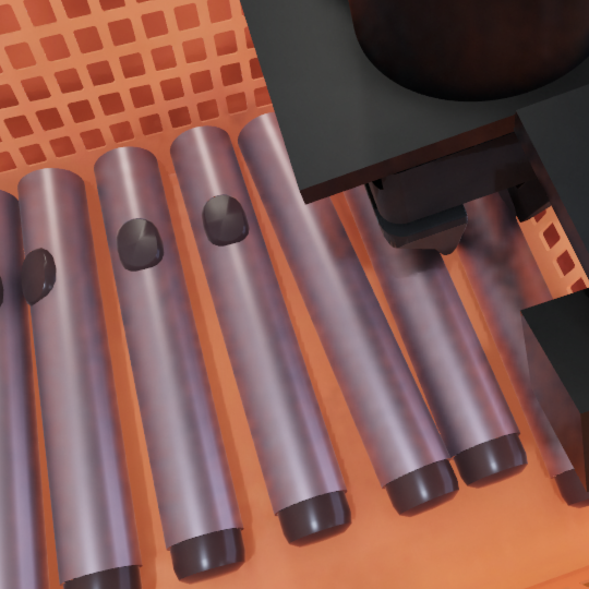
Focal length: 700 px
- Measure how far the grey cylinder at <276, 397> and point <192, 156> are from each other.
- roughly 91 millimeters
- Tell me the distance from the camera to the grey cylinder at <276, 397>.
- roughly 206 millimeters
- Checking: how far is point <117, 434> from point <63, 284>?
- roughly 51 millimeters
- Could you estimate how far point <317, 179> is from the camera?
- roughly 145 millimeters
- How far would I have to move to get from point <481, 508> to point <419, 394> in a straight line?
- roughly 43 millimeters
